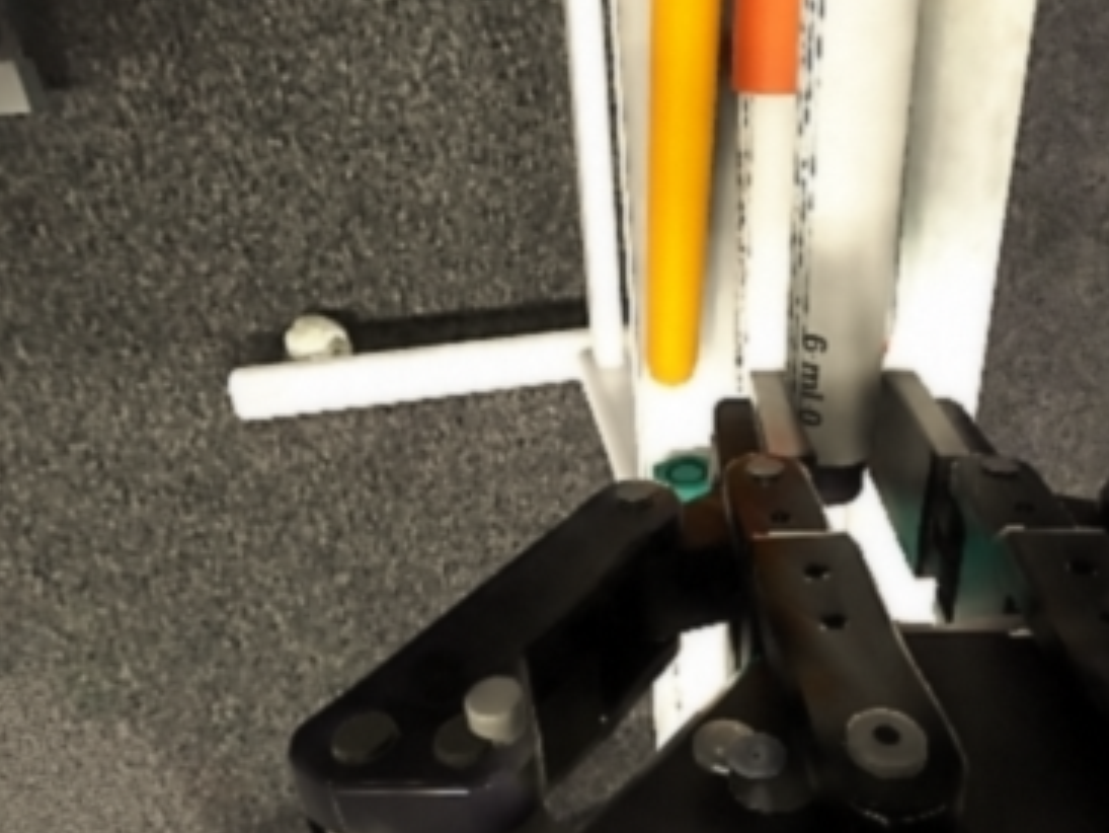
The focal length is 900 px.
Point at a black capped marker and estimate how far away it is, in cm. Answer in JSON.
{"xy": [827, 262], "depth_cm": 14.5}
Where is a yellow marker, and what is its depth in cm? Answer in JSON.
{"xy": [669, 262], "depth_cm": 21.5}
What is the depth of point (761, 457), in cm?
12.7
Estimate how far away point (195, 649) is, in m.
1.14
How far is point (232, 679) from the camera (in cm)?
117.1
